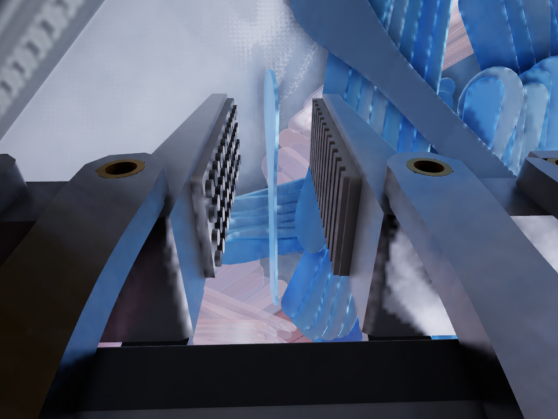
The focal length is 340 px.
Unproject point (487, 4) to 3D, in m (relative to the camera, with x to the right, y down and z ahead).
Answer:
(0.071, -0.070, 0.116)

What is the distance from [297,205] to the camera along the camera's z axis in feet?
0.542

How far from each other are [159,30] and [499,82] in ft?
0.407

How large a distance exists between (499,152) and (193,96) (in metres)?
0.131

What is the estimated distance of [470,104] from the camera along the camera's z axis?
0.427ft

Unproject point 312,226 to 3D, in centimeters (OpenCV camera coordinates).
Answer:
(1.6, 0.8, 16.1)

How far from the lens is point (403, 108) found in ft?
0.384

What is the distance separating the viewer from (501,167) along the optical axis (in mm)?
109

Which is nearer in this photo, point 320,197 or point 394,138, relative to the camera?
point 320,197

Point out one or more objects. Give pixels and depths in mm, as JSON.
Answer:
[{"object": "blue spatula", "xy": [271, 116], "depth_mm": 141}]

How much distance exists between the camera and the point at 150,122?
0.151 m

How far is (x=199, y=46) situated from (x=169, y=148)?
0.086m

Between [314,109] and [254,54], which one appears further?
[254,54]

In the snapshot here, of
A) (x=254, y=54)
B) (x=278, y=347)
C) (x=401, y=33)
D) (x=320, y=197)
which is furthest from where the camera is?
(x=254, y=54)

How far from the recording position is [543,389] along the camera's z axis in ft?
0.066

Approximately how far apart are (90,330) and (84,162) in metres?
0.153

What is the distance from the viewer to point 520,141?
141 millimetres

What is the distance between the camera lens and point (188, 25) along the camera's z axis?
126mm
